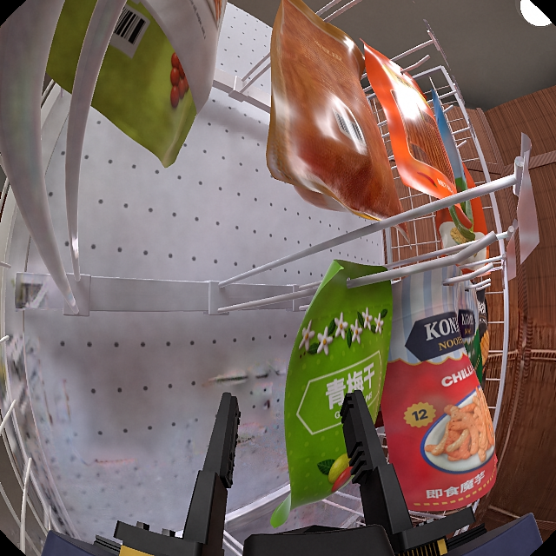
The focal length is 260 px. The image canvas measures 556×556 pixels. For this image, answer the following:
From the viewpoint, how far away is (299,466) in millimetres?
122

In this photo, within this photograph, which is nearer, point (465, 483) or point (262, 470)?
point (465, 483)

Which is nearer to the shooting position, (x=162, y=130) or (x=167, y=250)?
(x=162, y=130)

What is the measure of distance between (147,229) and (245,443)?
31.3 centimetres

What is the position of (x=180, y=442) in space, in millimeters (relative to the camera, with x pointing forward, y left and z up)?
(256, 120, -201)

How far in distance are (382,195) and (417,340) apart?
13.7 centimetres

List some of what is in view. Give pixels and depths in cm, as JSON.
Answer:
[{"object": "hanging brown-orange packet", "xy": [350, 155], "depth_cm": 13.3}]

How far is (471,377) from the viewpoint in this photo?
183 mm

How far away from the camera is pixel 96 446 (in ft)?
0.622

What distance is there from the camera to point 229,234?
334 mm

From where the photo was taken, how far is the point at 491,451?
140mm

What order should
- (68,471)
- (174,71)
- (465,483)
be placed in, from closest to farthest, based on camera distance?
1. (174,71)
2. (465,483)
3. (68,471)

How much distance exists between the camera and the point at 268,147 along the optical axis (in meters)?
0.099

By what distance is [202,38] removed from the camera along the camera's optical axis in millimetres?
62

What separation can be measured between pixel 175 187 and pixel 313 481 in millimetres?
322

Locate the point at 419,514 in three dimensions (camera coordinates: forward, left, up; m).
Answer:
(0.201, -0.187, -0.313)

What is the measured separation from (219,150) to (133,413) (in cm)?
35.3

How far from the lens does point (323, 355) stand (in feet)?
0.463
